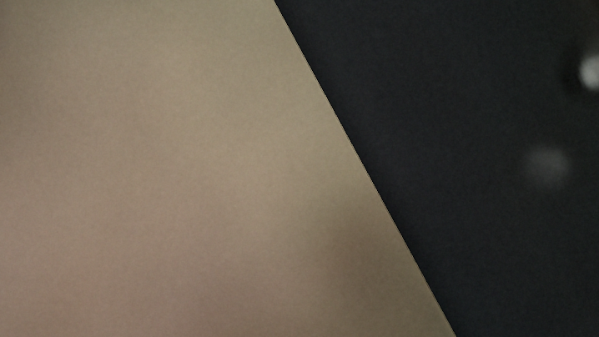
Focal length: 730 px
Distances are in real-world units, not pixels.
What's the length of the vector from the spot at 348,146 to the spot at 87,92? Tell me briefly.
45 mm or so.
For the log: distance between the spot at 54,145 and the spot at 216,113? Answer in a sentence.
It comes to 27 mm.
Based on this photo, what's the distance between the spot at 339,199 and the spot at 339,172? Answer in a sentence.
It's about 5 mm.
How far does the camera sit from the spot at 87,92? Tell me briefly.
Roughly 124 mm.
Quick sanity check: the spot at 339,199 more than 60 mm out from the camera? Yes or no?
yes
